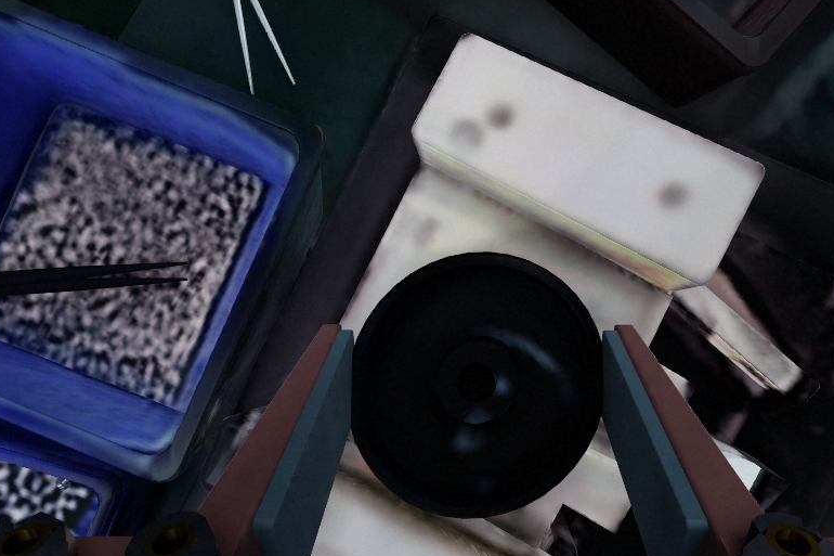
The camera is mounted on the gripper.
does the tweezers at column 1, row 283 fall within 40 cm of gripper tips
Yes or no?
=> Yes
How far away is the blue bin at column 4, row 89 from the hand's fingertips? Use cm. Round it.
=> ~22 cm
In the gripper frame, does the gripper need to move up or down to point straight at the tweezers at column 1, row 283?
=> Down
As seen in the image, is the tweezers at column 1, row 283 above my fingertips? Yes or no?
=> Yes
